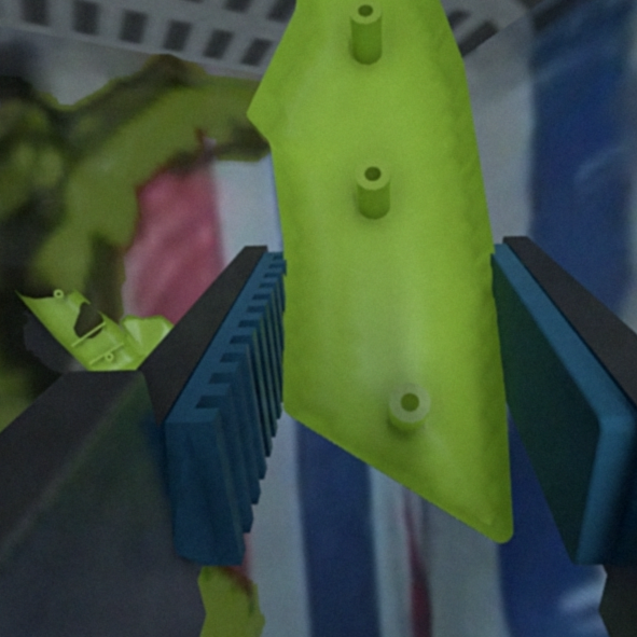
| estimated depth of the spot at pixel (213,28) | 15.5 inches. |
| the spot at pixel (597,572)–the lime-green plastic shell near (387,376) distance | 14.0 inches. |
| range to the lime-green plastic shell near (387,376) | 3.2 inches. |
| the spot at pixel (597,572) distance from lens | 13.5 inches. |
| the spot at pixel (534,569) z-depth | 15.4 inches. |
